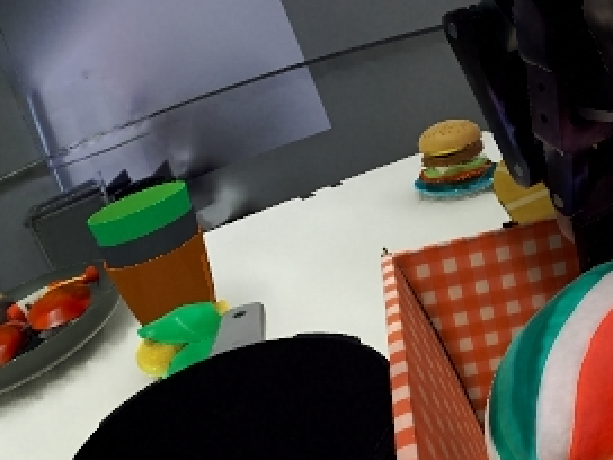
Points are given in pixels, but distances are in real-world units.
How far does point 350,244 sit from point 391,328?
0.36 m

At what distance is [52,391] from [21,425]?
0.04 metres

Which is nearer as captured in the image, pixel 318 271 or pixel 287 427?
pixel 287 427

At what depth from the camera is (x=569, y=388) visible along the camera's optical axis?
106mm

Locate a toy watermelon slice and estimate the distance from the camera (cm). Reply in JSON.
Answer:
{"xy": [544, 422], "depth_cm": 10.5}

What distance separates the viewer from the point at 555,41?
0.356 feet

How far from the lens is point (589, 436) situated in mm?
101

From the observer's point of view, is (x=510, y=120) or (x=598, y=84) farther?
(x=510, y=120)

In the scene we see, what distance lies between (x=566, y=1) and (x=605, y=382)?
0.278ft

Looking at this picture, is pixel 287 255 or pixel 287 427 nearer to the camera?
pixel 287 427

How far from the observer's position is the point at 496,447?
0.12 m

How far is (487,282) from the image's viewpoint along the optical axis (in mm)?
197

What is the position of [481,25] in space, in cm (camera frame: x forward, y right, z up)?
(14.6, 5.0, 6.0)

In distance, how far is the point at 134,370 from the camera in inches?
15.42

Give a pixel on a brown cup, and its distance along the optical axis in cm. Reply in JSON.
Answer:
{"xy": [179, 233], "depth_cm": 37.1}

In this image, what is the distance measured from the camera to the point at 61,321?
0.46m

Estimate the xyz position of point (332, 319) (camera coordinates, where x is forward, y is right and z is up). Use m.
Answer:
(0.381, 0.018, -0.062)

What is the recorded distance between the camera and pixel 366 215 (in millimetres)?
573

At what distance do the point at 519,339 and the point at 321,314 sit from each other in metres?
0.27
